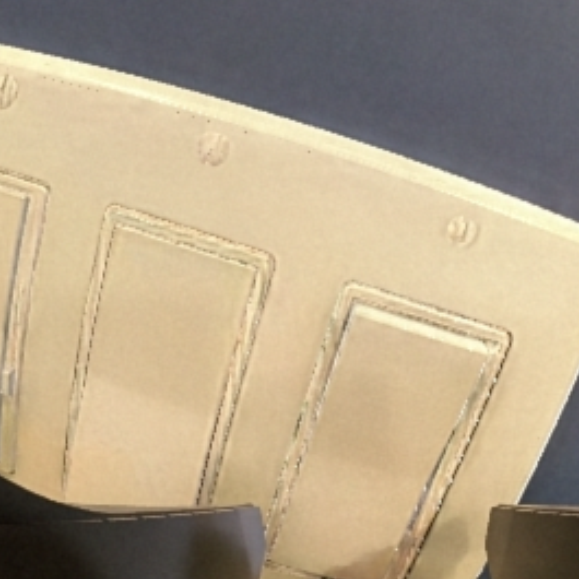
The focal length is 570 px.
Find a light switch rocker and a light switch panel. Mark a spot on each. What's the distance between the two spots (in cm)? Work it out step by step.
Light switch rocker: at (333, 507), depth ≈ 10.9 cm
Light switch panel: at (341, 228), depth ≈ 9.8 cm
Difference in the image plane ≈ 5.5 cm
Depth difference = 10.9 - 9.8 = 1.1 cm
Straight-line distance = sqrt(difference in the image plane^2 + depth difference^2) = sqrt(5.5^2 + 1.1^2) = 5.6 cm
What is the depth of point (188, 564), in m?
0.064
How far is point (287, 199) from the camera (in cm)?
9.7
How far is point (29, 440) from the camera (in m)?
0.105
